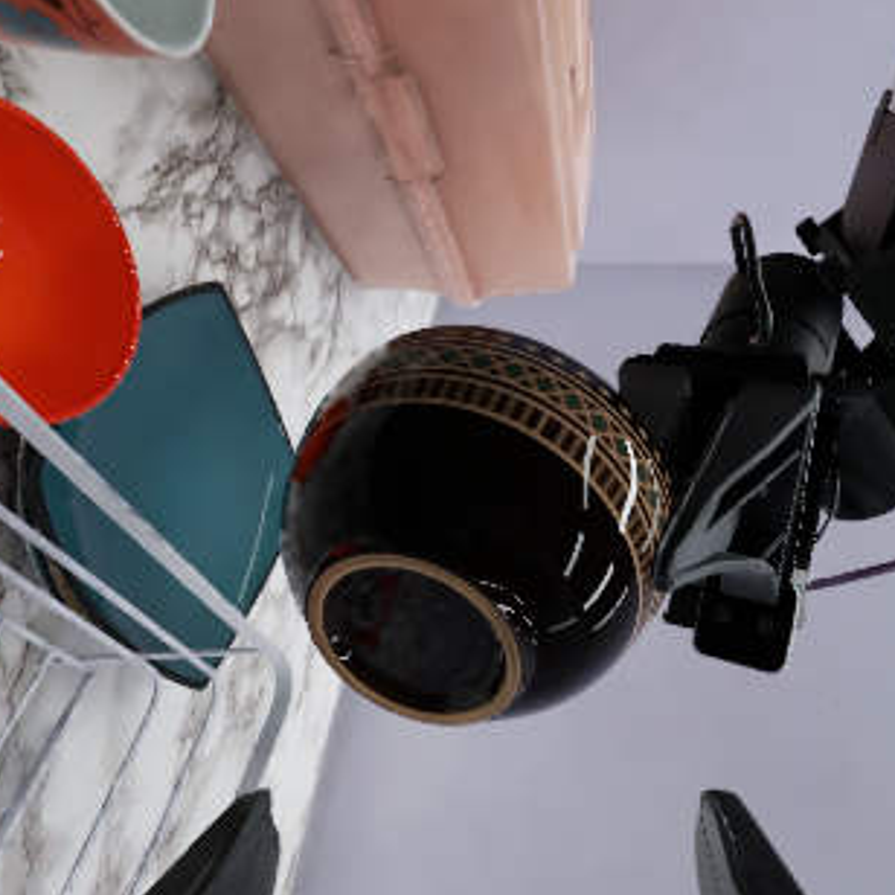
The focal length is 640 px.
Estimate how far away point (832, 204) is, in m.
0.79
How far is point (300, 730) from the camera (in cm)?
58.1
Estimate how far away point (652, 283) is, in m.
0.88
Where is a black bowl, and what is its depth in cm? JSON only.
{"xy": [495, 597], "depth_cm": 13.5}
